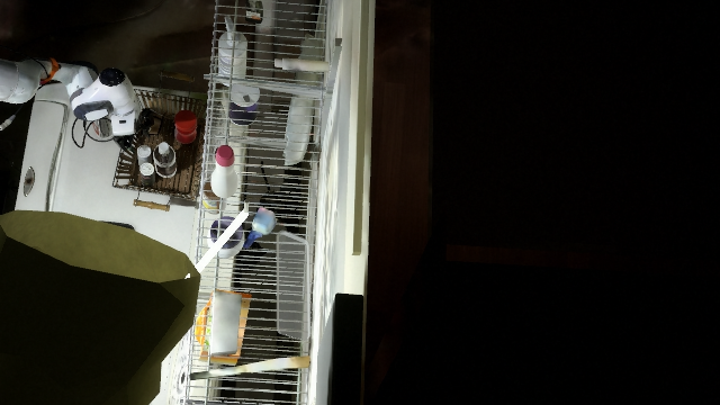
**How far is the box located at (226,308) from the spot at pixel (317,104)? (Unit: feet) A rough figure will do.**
Just about 4 feet.

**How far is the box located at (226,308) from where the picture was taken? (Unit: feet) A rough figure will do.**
Roughly 11 feet.

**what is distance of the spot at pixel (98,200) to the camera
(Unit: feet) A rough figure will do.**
Close to 14 feet.

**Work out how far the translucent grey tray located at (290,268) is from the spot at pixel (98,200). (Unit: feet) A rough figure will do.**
approx 3 feet

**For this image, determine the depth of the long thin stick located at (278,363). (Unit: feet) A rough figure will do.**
Somewhere near 11 feet.

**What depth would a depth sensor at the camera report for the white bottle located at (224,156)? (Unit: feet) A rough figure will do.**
11 feet from the camera.

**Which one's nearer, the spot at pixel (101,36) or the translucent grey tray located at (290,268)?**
Closer: the translucent grey tray located at (290,268)

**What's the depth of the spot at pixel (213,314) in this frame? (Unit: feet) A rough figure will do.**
11 feet from the camera.

